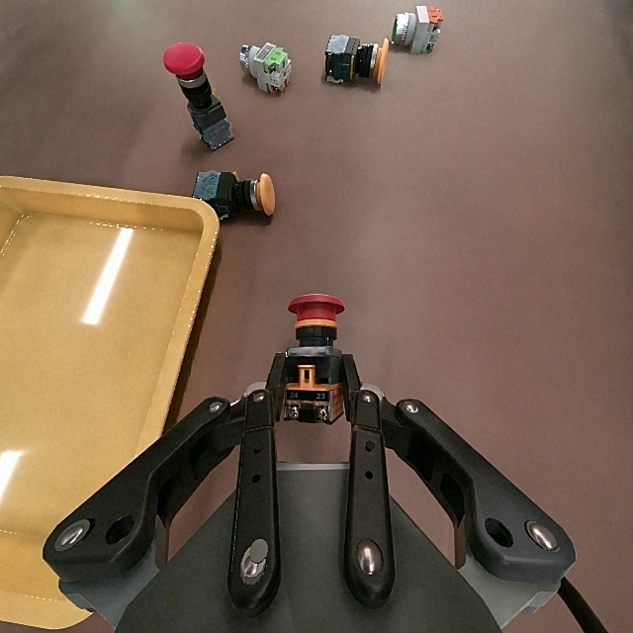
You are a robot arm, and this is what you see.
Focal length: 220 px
the push button at [266, 58] lateral offset from jaws: 63 millimeters left
the push button at [266, 58] vertical displacement from end effector boresight, wrist camera: 287 millimeters up
the push button at [266, 58] along-axis offset from the gripper tips: 254 millimeters
